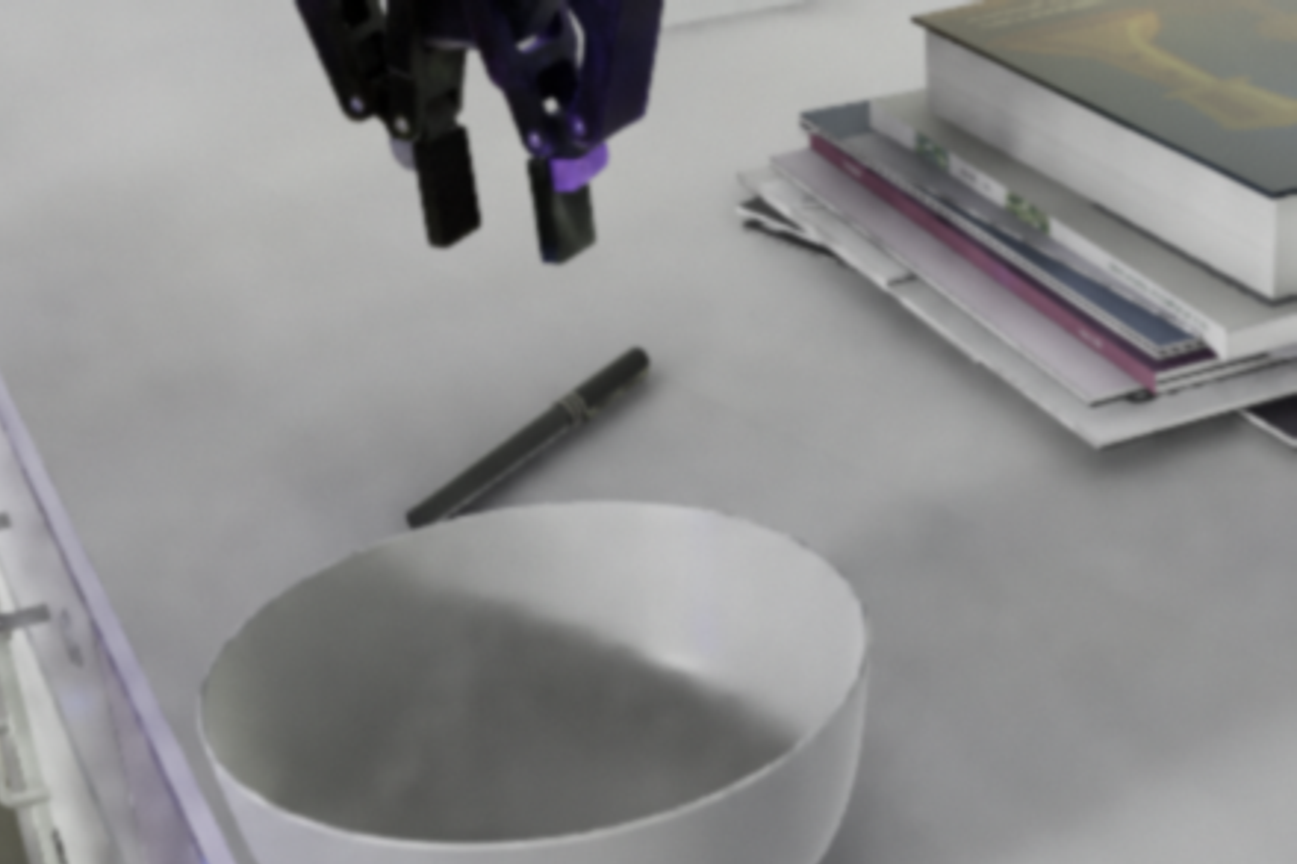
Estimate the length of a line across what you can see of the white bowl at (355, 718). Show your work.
Real size ≈ 17.1 cm
Edge pixels: (198, 722), (863, 722)
Size in pixels = 863 − 198 = 665 px
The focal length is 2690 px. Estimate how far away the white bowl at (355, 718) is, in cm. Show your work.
Distance = focal length × real size ÷ size in pixels = 2690 × 17.1 ÷ 665 = 69.2 cm
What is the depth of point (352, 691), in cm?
74.5
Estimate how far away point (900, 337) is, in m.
0.991
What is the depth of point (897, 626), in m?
0.803
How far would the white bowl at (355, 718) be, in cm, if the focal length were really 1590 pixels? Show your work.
Distance = focal length × real size ÷ size in pixels = 1590 × 17.1 ÷ 665 = 40.9 cm
